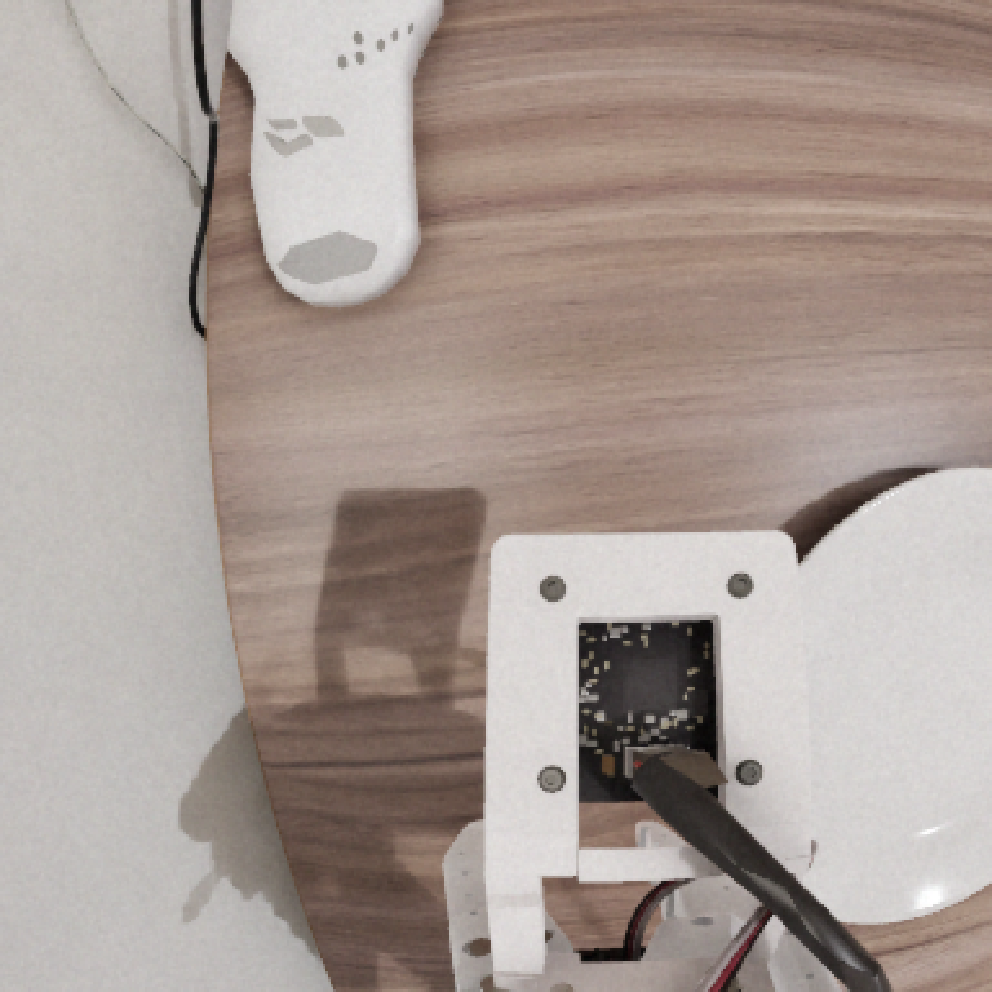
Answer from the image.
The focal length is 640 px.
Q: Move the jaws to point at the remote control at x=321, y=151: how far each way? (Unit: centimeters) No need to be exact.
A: Correction is 8 centimeters to the left and 21 centimeters up.
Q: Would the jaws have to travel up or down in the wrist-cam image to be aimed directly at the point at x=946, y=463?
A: Needs to go up.
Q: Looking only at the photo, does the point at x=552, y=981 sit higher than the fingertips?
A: No.
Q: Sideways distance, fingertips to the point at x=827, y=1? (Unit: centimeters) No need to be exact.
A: Roughly 10 centimeters to the right for the point at x=827, y=1.
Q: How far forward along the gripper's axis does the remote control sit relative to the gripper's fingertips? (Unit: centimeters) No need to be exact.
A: The remote control is 2 centimeters ahead.
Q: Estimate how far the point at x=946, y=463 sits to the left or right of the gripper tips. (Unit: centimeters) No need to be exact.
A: 13 centimeters to the right or so.
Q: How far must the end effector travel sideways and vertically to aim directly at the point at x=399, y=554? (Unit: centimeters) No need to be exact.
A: Shift it 6 centimeters to the left and 8 centimeters up.
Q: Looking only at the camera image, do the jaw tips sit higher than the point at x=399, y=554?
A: No.
